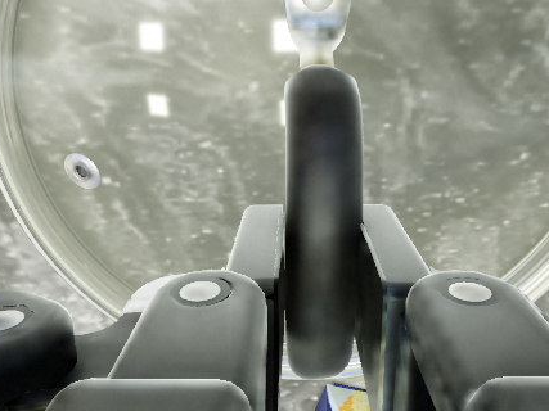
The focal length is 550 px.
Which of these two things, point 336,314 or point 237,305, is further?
point 336,314

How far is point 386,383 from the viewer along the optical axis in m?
0.066

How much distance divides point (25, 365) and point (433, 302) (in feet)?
0.122

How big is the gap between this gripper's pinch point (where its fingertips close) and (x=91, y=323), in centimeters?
11.6

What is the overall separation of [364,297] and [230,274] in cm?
3.0

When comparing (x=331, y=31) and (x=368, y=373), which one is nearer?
(x=368, y=373)

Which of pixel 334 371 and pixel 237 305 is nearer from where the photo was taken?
pixel 237 305

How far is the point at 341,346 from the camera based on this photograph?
0.094 metres

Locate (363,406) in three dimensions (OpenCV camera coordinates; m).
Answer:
(0.032, 0.072, 0.196)

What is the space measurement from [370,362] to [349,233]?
0.020 m

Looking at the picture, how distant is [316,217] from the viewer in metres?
0.083

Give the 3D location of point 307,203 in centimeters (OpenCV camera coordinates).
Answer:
(0.5, 0.0, 8.3)

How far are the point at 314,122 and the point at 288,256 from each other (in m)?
0.021

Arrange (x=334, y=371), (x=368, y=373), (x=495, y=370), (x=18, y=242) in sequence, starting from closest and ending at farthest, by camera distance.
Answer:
(x=495, y=370) < (x=368, y=373) < (x=334, y=371) < (x=18, y=242)

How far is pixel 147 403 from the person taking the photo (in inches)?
1.20

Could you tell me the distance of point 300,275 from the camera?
8.6 centimetres

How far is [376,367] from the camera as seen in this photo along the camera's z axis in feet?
0.229

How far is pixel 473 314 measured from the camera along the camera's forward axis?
5.0cm

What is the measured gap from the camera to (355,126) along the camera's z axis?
0.276 ft

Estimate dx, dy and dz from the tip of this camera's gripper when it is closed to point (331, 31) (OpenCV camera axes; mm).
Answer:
(3, -43, 4)

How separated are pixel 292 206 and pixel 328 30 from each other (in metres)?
0.041

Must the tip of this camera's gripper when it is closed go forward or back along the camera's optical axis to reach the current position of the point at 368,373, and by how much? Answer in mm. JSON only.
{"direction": "back", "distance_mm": 24}

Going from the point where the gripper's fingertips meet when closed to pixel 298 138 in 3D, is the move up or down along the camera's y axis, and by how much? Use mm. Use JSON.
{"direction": "up", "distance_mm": 20}

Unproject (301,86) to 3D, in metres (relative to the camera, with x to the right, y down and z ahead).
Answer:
(0.004, -0.019, 0.085)

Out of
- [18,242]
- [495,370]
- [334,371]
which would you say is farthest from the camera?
[18,242]

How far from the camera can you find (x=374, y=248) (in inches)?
2.94
